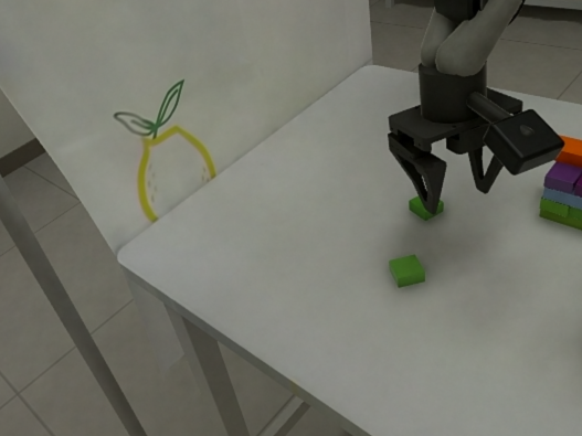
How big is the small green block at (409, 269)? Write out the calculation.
Physical size ~ 3.3 cm
Edges: (391, 274), (422, 267)
Size in pixels = sqrt((422 - 391)**2 + (274 - 267)**2) = 32 px
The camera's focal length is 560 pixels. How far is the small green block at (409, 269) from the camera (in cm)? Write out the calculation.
Distance = focal length * physical size / size in pixels = 560 * 3.3 / 32 = 57.8 cm
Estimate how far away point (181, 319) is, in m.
0.765
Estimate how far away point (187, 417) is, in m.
1.359
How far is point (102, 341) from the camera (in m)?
1.603
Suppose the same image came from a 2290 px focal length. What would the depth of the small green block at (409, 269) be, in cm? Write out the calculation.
Distance = focal length * physical size / size in pixels = 2290 * 3.3 / 32 = 236.2 cm
